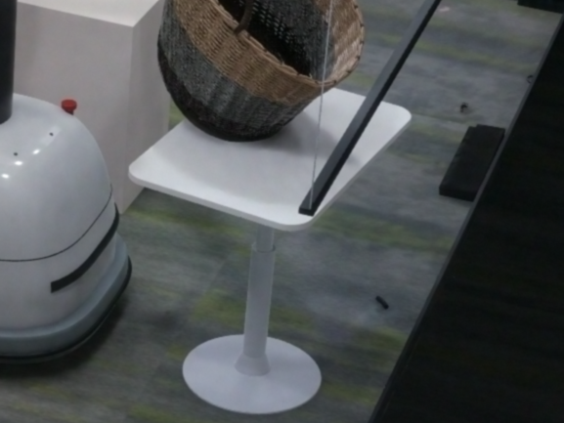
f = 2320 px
How far do you reckon the spot at pixel (263, 217) is from the black rectangular block at pixel (473, 146), in meters? Tell me briefly. Approximately 1.6 m.
The spot at pixel (182, 186) or the black rectangular block at pixel (473, 146): which one is farther away from the camera? Tell me briefly. Looks like the black rectangular block at pixel (473, 146).
The spot at pixel (415, 180) or the spot at pixel (263, 217): which one is farther away from the camera? Tell me briefly. The farther one is the spot at pixel (415, 180).
what's the real distance the spot at pixel (182, 186) to the spot at pixel (481, 171)
Measure in meters. Tell me briefly. approx 1.5 m
